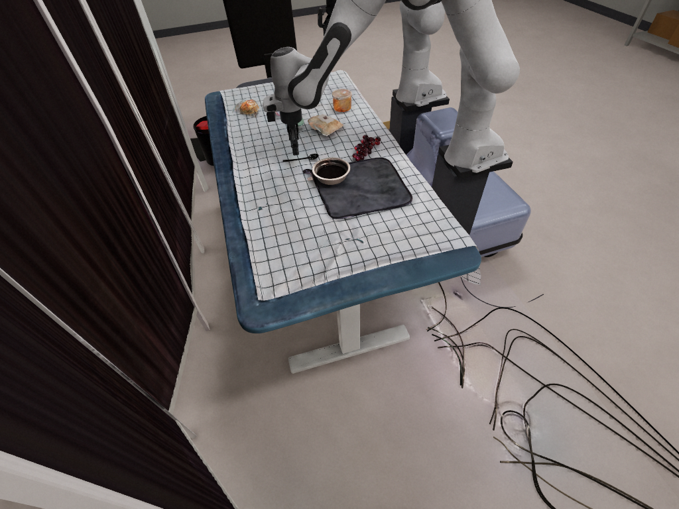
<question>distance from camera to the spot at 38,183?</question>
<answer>0.77 m</answer>
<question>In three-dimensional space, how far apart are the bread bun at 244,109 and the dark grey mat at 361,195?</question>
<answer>0.77 m</answer>
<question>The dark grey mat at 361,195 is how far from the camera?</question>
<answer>1.25 m</answer>
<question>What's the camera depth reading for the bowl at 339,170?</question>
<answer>1.32 m</answer>
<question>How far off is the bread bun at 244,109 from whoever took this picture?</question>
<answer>1.63 m</answer>
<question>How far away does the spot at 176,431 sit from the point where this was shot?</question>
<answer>1.14 m</answer>
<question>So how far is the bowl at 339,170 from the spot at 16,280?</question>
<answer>0.94 m</answer>
